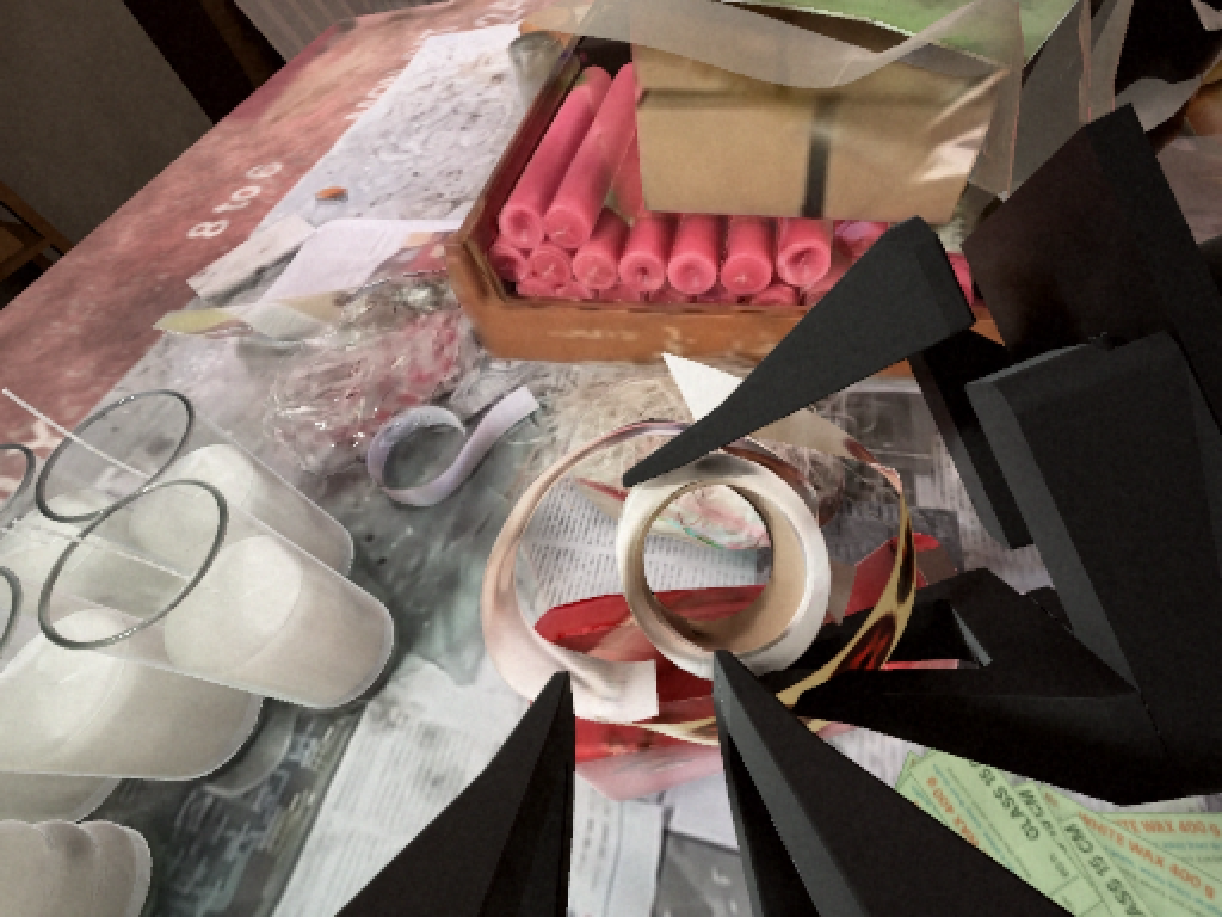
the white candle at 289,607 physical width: 0.08 m
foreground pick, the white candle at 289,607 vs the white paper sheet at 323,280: the white candle
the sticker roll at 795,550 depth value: 0.14 m
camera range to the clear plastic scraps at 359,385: 0.45 m
